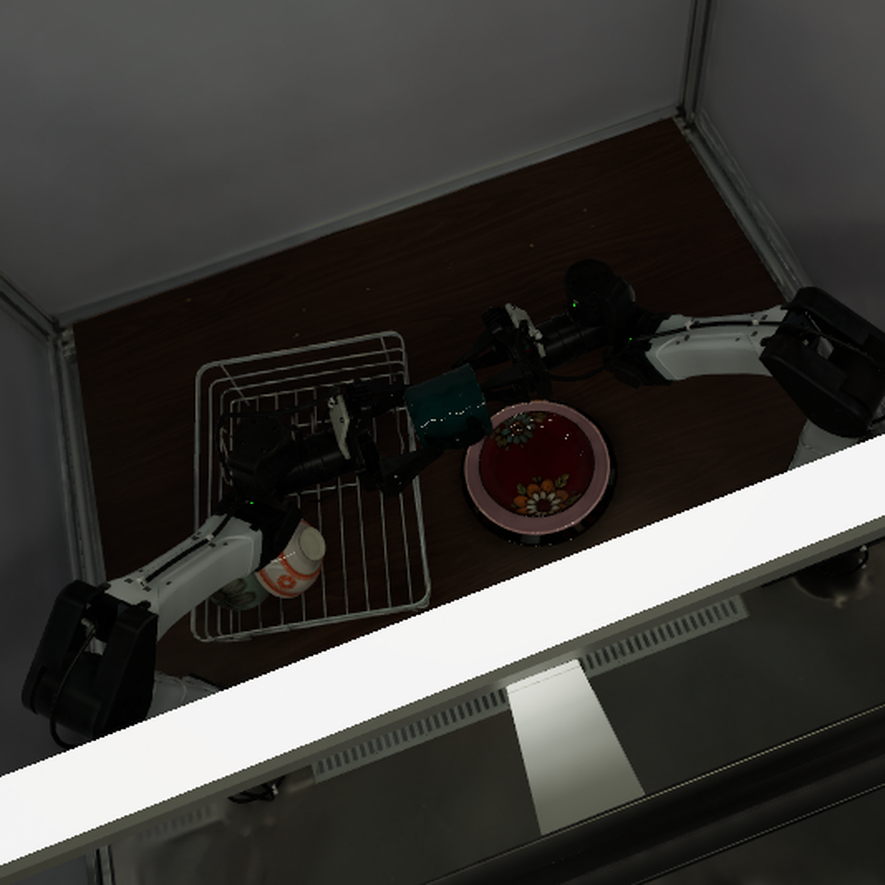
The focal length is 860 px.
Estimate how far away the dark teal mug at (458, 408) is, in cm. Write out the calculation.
True span ≈ 8.7 cm
Edges: (413, 427), (483, 399)
Span in the image = √((483 − 413)² + (427 − 399)²) = 75 px
Distance = focal length × true span ÷ span in the image = 860 × 8.7 ÷ 75 = 99.8 cm
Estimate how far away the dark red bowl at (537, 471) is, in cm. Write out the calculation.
True span ≈ 16.0 cm
Edges: (479, 464), (594, 464)
Span in the image = 594 − 479 = 115 px
Distance = focal length × true span ÷ span in the image = 860 × 16.0 ÷ 115 = 119.7 cm
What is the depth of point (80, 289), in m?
1.46
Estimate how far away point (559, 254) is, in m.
1.42
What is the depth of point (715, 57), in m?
1.44
